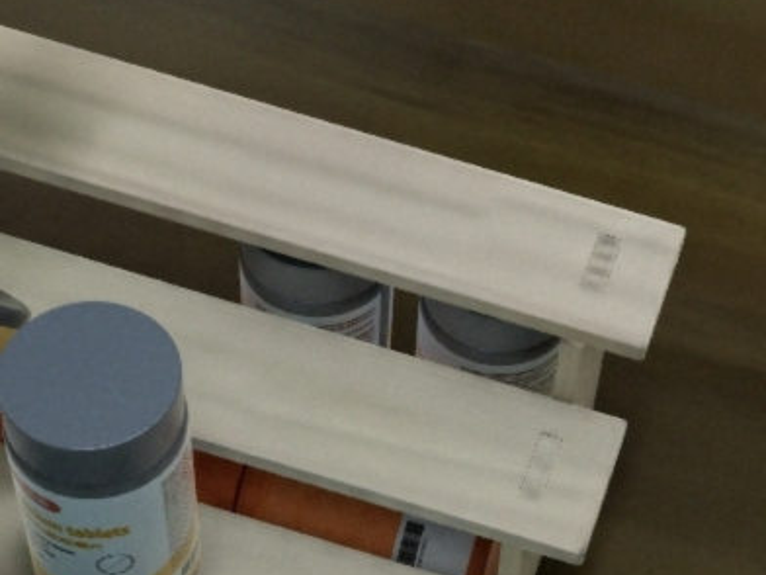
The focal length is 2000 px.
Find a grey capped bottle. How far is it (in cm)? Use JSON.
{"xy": [147, 562], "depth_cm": 61.4}
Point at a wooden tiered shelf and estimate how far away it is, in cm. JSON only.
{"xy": [258, 159], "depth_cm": 66.2}
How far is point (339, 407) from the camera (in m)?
0.656
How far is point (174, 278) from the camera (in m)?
0.780
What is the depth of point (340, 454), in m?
0.645
